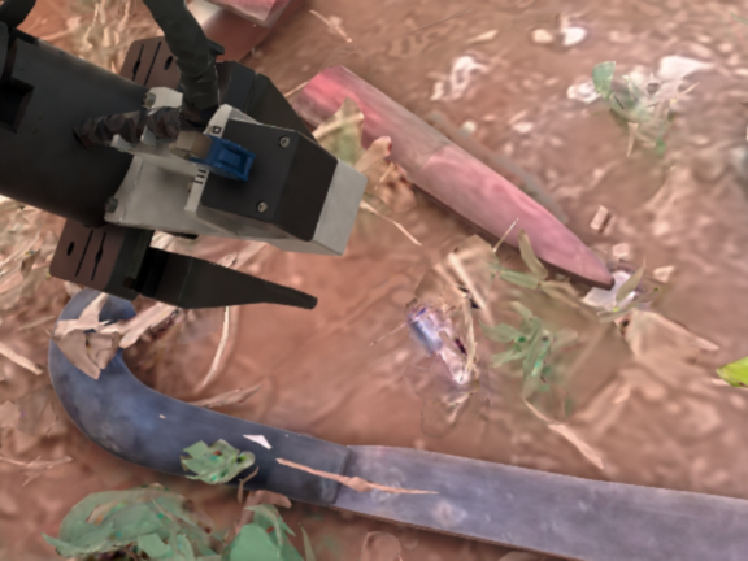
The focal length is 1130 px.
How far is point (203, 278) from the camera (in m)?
0.42
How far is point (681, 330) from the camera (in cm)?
55.1
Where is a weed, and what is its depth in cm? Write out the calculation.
Position in the image: (108, 536)
Endpoints: (48, 543), (160, 525)
Span in pixels = sqrt((160 - 48)**2 + (543 - 525)**2) = 113 px
Actual span ~ 4.8 cm
Distance from the camera = focal length * actual span / span in pixels = 1130 * 4.8 / 113 = 48.0 cm
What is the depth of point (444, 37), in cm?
66.9
